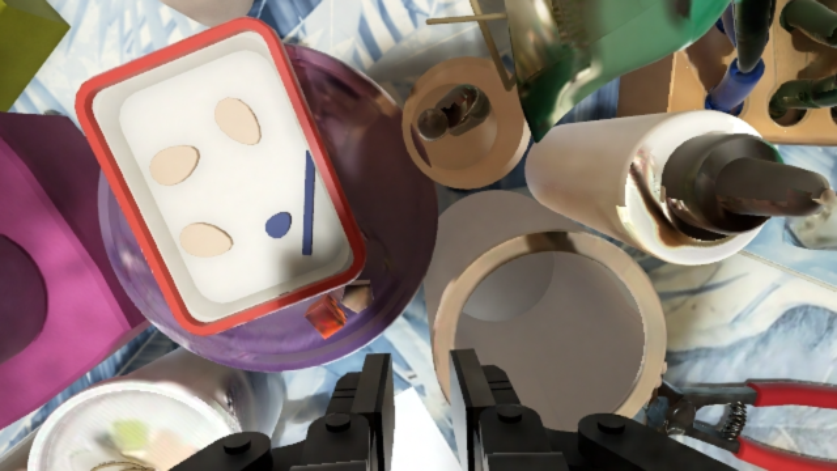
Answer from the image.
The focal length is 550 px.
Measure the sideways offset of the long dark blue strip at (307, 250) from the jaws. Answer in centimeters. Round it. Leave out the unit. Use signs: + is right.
-5
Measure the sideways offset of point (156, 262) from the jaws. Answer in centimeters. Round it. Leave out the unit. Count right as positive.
-12
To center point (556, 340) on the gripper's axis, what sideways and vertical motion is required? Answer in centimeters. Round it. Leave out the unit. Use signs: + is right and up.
8, -5
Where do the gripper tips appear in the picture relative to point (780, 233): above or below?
below
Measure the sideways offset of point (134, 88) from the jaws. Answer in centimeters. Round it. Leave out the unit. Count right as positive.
-13
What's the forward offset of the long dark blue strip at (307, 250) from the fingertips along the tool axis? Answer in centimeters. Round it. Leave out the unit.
13
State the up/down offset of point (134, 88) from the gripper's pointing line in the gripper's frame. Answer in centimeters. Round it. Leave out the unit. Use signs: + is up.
9
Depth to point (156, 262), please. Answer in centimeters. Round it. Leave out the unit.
26
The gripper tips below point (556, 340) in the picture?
yes
